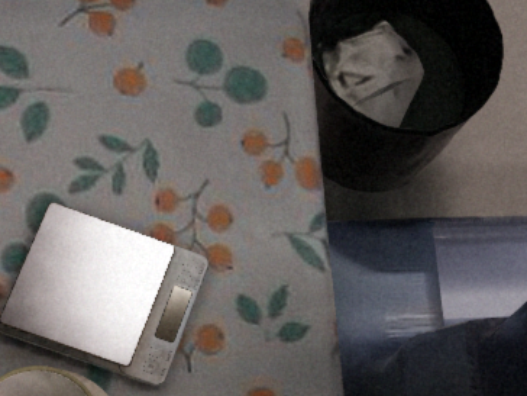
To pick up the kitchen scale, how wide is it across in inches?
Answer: 4.9 inches.
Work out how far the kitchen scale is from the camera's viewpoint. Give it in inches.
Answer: 33.9 inches.
